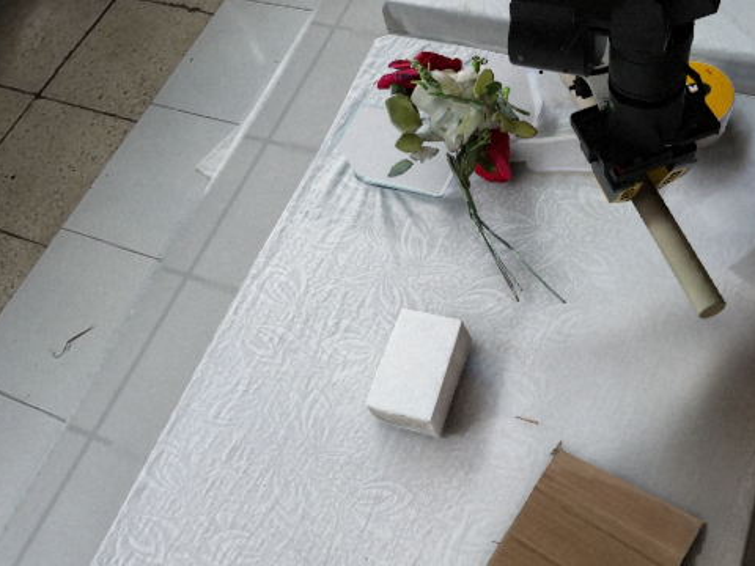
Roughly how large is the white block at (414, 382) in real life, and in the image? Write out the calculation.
Real size: about 10.4 cm
Endpoints: (400, 427), (437, 316)
Size in pixels = sqrt((437 - 400)^2 + (427 - 316)^2) = 117 px
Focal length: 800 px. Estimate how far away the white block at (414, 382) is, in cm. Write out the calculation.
Distance = focal length * real size / size in pixels = 800 * 10.4 / 117 = 71.1 cm
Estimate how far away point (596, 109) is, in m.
0.664
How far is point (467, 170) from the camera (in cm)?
79.5
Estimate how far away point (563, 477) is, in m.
0.654
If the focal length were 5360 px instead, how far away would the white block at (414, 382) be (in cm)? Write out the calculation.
Distance = focal length * real size / size in pixels = 5360 * 10.4 / 117 = 476.4 cm
